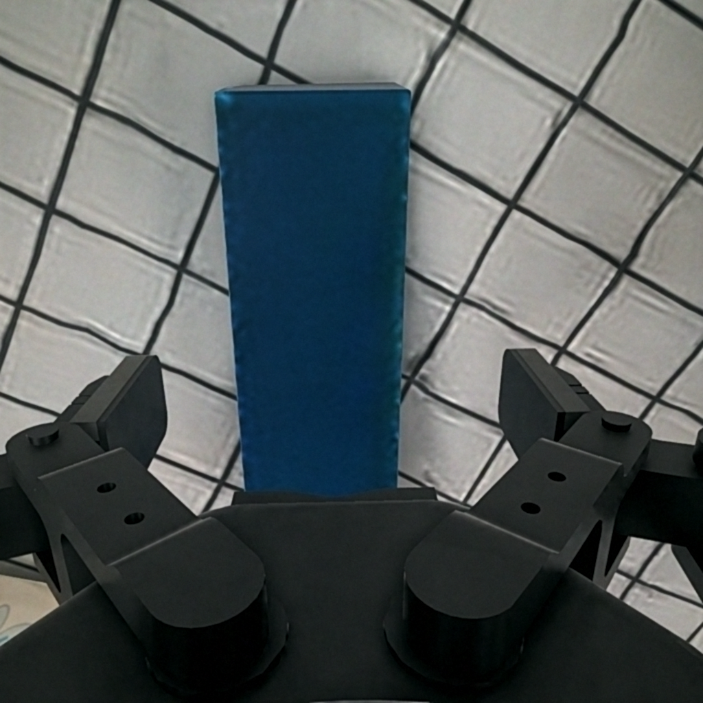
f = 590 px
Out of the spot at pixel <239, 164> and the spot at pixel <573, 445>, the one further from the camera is the spot at pixel <239, 164>.
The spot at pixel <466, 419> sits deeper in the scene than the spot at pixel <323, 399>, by 4.1 centimetres.
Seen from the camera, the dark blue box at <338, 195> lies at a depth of 16.8 centimetres.
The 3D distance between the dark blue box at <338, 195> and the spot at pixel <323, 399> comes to 6.5 centimetres.
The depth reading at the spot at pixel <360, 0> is 18.0 centimetres.
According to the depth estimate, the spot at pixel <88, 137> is 19.3 centimetres from the camera.
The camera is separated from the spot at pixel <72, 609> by 6.8 centimetres.
